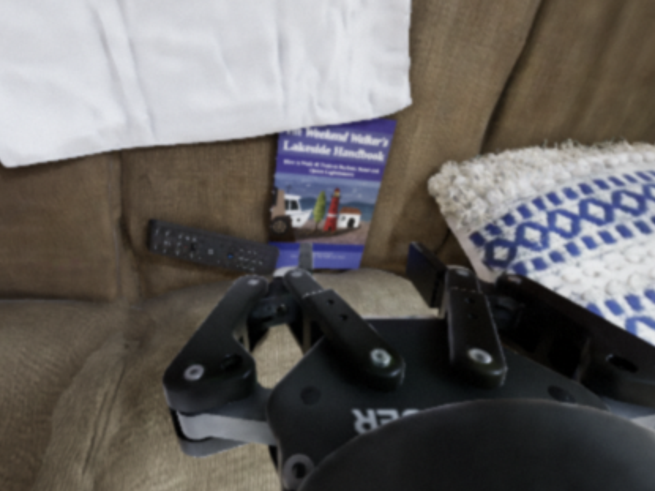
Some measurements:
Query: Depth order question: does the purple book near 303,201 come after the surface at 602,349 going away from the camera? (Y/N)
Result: Y
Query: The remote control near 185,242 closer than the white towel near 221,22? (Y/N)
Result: N
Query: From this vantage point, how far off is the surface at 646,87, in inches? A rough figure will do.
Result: 18 in
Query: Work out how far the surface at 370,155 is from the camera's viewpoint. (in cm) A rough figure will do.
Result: 38 cm
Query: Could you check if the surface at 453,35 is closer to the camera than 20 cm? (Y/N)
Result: N
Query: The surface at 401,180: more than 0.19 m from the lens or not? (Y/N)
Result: Y
